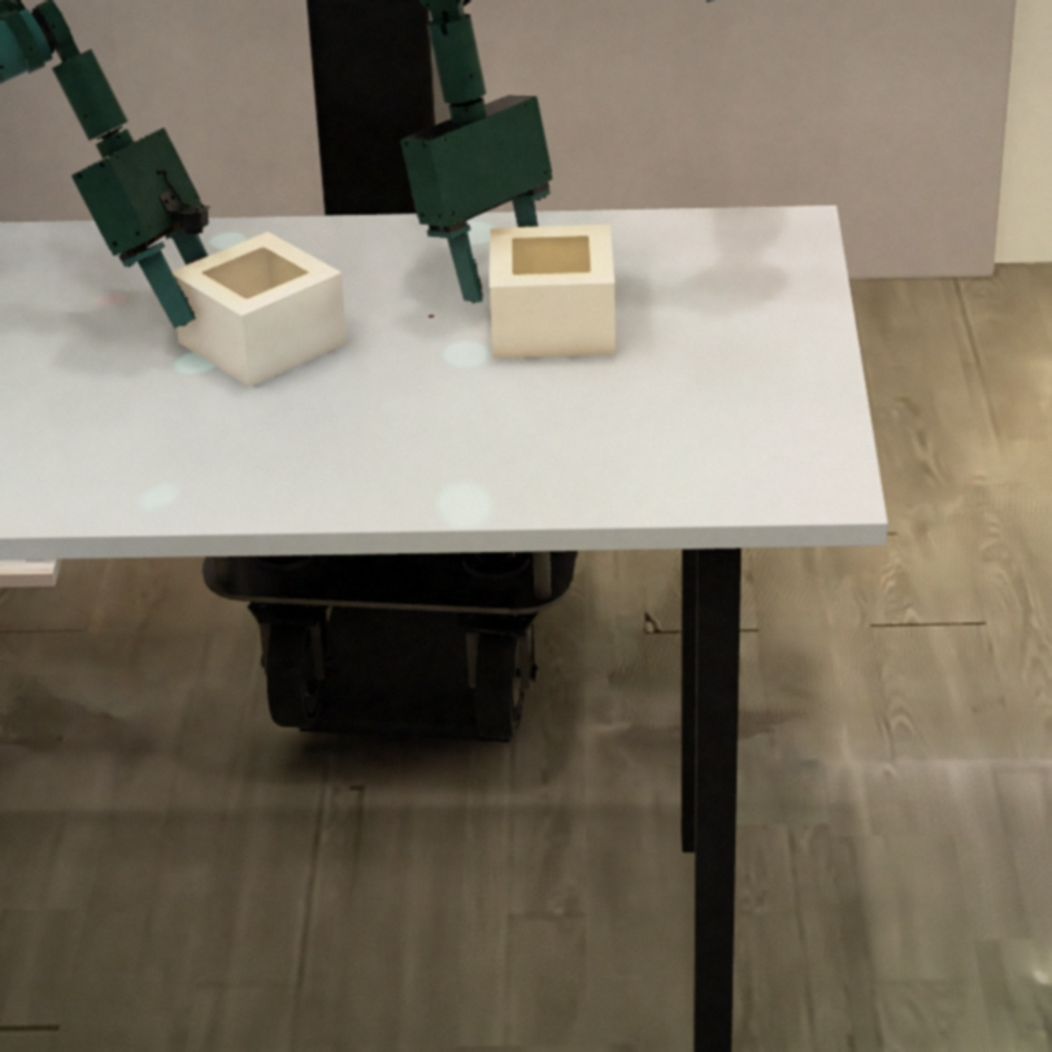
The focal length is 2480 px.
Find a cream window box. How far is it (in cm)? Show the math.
Pixel: (255, 321)
Opposite edges: (179, 342), (341, 275)
Size in pixels = √((341 - 179)² + (342 - 275)²) = 175 px
Physical size ≈ 18.3 cm
Distance = focal length · physical size / size in pixels = 2480 · 18.3 / 175 = 259.3 cm
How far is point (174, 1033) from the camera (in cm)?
283.8
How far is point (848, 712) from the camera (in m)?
3.27
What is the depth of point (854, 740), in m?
3.23
